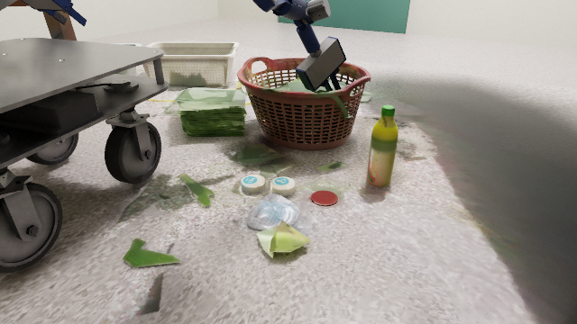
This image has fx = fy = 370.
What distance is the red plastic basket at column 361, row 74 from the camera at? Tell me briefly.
Somewhere near 132.4 cm.
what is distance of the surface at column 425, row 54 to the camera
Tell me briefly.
Roughly 256.7 cm from the viewpoint.
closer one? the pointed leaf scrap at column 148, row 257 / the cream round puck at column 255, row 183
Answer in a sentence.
The pointed leaf scrap is the nearer one.
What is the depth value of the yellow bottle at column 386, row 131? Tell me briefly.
Roughly 97.3 cm from the viewpoint.
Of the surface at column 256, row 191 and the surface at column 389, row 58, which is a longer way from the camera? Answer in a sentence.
The surface at column 389, row 58 is further away.
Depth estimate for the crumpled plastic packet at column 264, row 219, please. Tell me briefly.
Maybe 89.6 cm.
